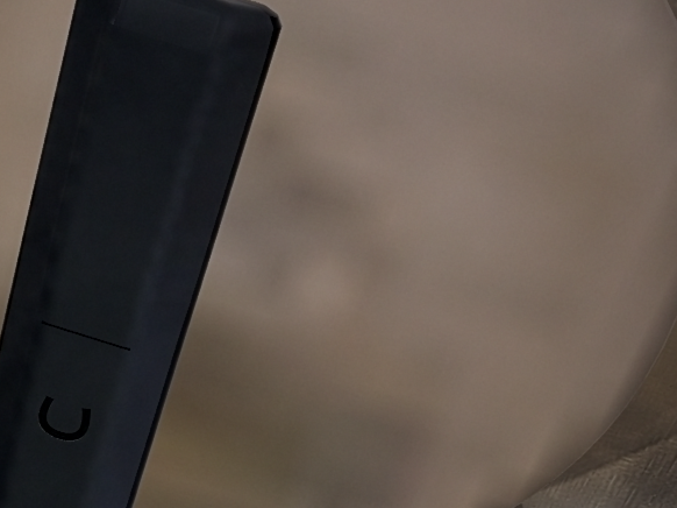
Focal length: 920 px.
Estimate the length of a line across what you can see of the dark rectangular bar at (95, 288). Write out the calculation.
Actual size ≈ 4.5 cm
Opposite edges: (16, 264), (191, 318)
Apparent size = √((191 − 16)² + (318 − 264)²) = 183 px
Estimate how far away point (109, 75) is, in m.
0.193
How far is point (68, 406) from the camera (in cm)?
23.0
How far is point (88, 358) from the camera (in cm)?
22.4
